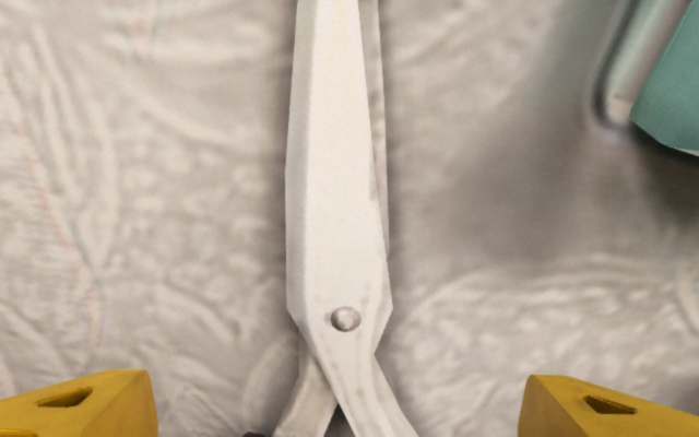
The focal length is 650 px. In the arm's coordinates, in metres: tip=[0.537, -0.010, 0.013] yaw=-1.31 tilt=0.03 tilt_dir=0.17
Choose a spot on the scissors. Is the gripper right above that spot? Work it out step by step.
Scissors: pixel (346, 189)
Spot straight below the gripper: (340, 318)
Error right in the picture ≈ 0.001 m
Error up in the picture ≈ 0.024 m
Picture right, in the arm's axes = (cos(yaw), sin(yaw)) = (cos(-1.31), sin(-1.31)) = (0.258, -0.966)
Picture up, in the arm's axes = (-sin(yaw), cos(yaw)) = (0.966, 0.258)
Move = error right × picture right + error up × picture up = 0.001 × (0.258, -0.966) + 0.024 × (0.966, 0.258) = (0.023, 0.005) m
Goal = tip + move = (0.537, -0.010) + (0.023, 0.005) = (0.560, -0.005) m
Length of the move = √(0.023² + 0.005²) = 0.024 m
Lined up (within 0.02 m)? 0.024 ≥ 0.02, so no
